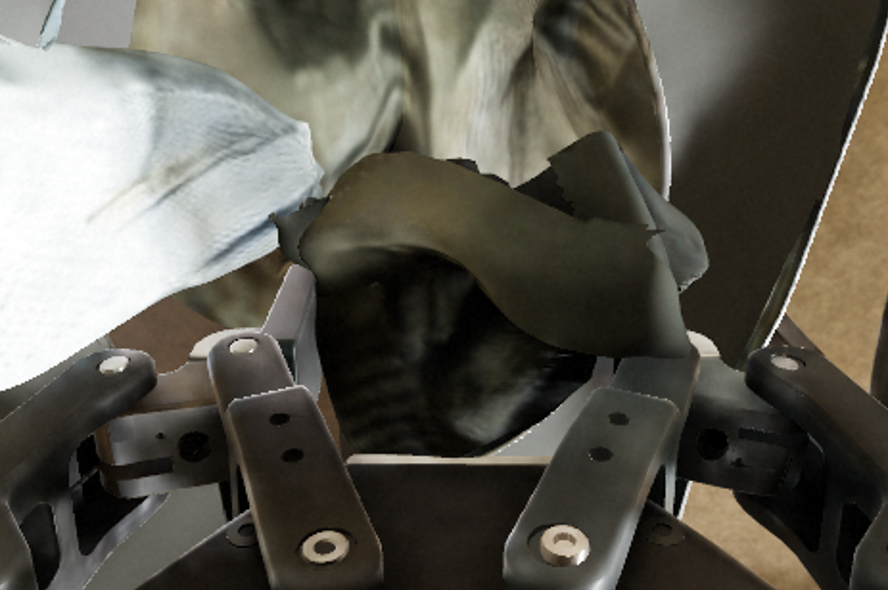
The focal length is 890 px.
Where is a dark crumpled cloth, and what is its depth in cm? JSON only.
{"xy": [584, 261], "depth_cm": 13.3}
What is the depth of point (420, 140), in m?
0.47
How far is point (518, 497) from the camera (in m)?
0.11
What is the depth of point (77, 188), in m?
0.32
